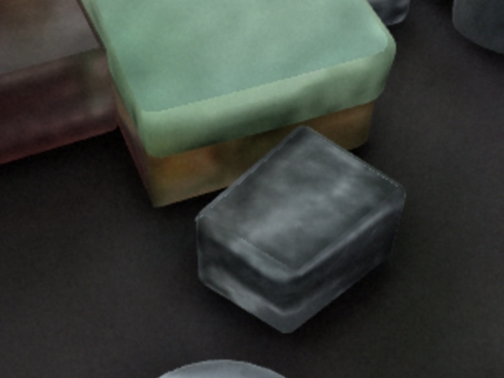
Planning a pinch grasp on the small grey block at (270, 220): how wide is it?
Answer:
~58 millimeters
